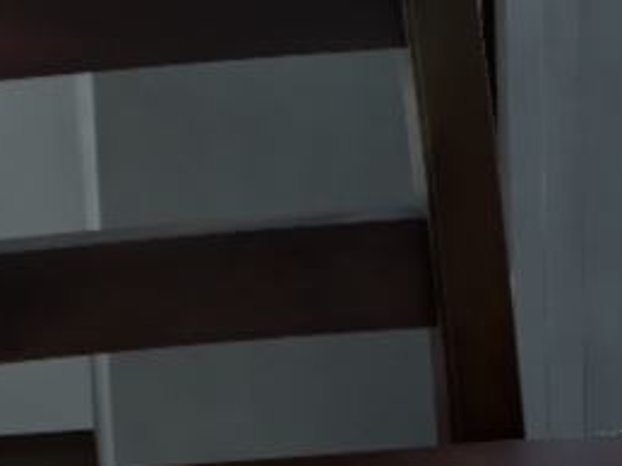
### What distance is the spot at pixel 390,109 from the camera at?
2.80 metres.

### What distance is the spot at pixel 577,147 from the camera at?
2.82 metres.

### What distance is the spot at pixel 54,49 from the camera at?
1.21 metres.

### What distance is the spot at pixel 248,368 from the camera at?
2.85 metres.

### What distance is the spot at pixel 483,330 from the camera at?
1.21 metres.

